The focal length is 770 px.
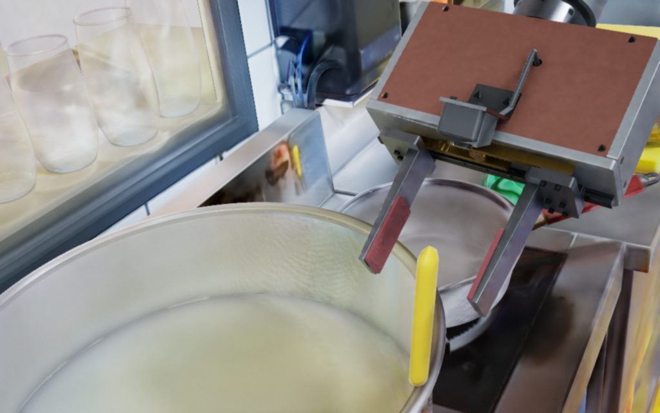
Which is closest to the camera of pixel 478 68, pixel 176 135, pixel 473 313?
pixel 478 68

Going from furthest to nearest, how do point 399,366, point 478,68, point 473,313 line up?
point 473,313 > point 399,366 > point 478,68

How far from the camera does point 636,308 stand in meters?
1.301

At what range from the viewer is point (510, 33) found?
44.9 cm

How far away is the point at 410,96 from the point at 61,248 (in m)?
0.550

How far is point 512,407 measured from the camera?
2.422 ft

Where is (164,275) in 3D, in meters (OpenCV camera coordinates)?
(-0.152, 0.064, 0.705)

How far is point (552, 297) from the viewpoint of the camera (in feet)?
2.879

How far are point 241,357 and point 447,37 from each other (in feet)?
1.074

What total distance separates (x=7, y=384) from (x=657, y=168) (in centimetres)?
89.6

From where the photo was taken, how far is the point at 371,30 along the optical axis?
111.3cm

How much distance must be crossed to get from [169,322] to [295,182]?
393 millimetres

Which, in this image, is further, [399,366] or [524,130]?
[399,366]

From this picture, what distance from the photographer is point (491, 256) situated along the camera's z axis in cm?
40.3

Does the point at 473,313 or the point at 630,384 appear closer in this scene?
the point at 473,313

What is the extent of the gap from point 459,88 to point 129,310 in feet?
1.310

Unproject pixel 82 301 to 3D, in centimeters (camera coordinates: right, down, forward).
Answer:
(-21.6, 8.3, 66.9)

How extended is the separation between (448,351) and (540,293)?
152 mm

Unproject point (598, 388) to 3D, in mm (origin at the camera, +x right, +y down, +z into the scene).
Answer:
(393, 266, 1123)

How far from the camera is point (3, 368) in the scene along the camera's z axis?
23.80 inches

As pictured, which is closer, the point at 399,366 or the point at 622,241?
the point at 399,366

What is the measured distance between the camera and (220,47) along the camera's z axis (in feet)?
3.513

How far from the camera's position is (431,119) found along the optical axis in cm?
44.3
